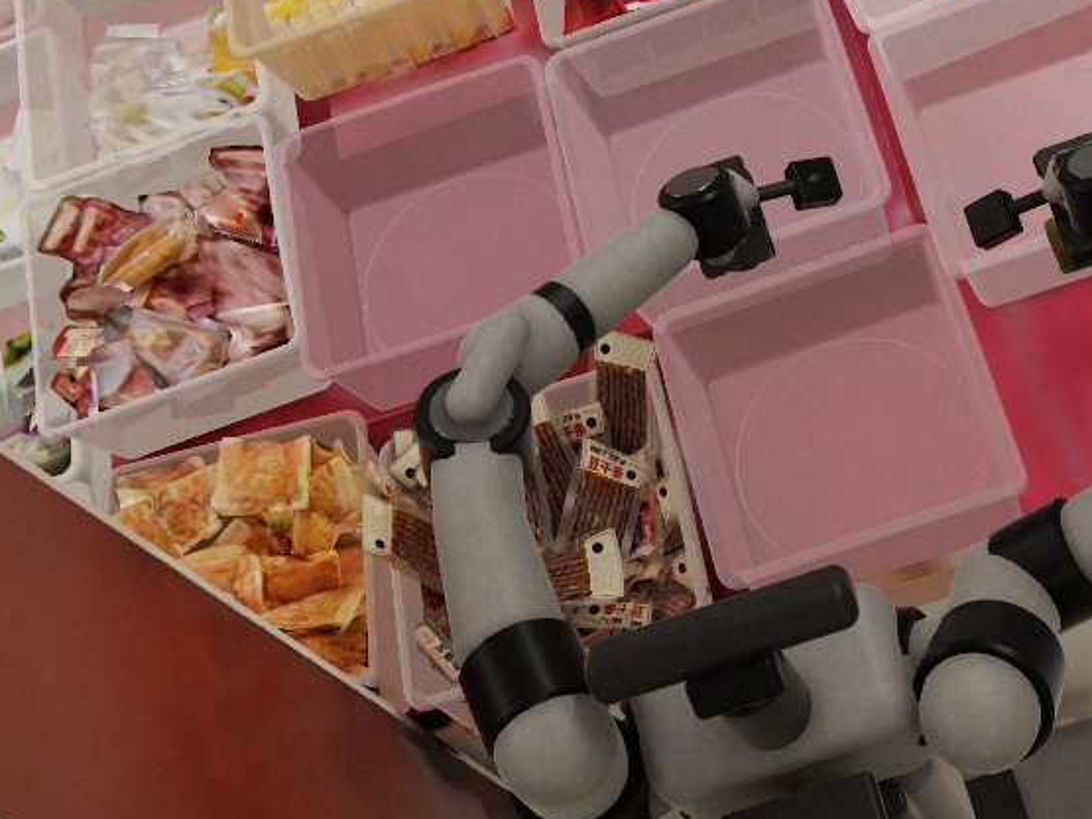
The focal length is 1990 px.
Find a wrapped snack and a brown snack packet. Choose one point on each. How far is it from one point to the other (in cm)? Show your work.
Wrapped snack: at (144, 260), depth ≈ 212.0 cm
Brown snack packet: at (608, 501), depth ≈ 190.9 cm
Difference across the image ≈ 54.1 cm
Depth difference = 212.0 − 190.9 = 21.1 cm
Straight-line distance = √(difference across the image² + depth difference²) = √(54.1² + 21.1²) = 58.1 cm
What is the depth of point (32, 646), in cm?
126.8
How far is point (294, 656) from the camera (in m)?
1.678
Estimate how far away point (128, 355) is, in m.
2.089
